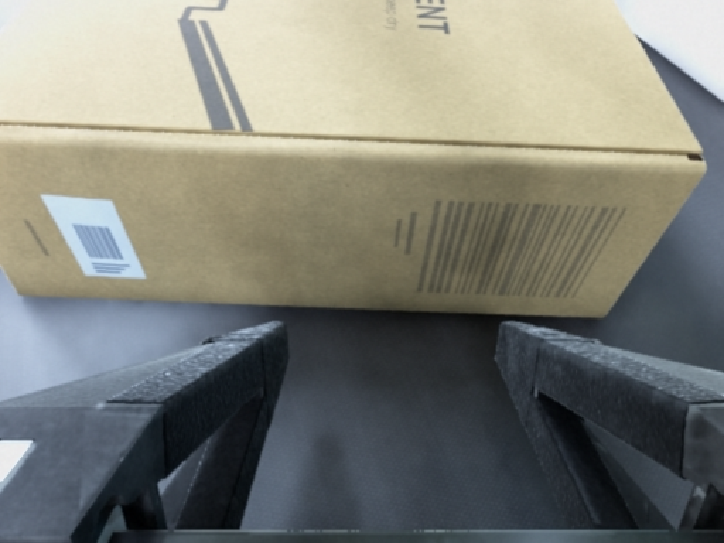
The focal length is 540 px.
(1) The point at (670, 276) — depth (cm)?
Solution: 20.4
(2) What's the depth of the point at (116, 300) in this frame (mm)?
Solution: 187
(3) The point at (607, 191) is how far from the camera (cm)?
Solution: 14.2
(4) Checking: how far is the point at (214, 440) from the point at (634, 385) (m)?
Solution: 0.083
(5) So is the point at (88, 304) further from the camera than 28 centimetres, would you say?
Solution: No
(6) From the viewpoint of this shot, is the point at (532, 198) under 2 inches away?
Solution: No
